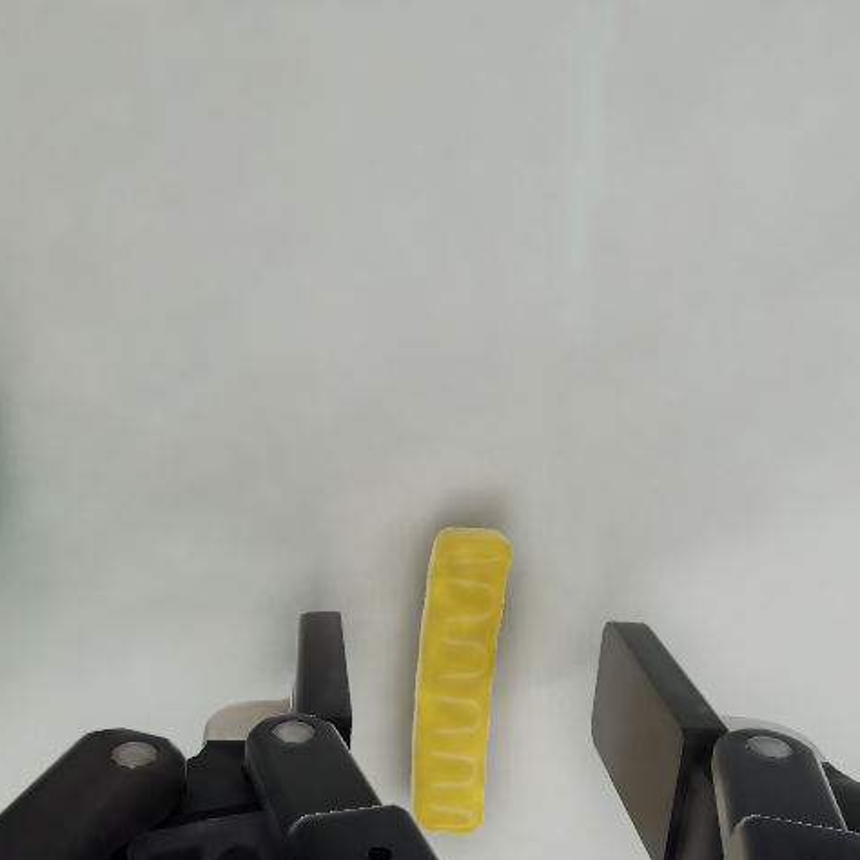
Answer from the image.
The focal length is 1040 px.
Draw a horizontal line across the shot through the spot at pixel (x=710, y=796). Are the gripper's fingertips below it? No.
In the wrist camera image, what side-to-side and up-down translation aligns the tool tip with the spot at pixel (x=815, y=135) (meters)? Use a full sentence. Move the gripper 0.050 m to the right and 0.082 m up.
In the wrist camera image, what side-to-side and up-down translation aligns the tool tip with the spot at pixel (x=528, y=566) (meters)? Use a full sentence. Move the gripper 0.011 m to the right and 0.013 m up.
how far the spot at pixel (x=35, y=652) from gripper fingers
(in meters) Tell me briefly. Estimated at 0.074 m.
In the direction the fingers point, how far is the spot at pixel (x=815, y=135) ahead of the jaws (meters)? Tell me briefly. Approximately 0.015 m.
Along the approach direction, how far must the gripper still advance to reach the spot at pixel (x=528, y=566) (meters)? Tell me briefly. Close to 0.011 m.
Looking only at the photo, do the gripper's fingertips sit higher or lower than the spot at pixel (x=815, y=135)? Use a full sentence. The gripper's fingertips are lower in the photo.
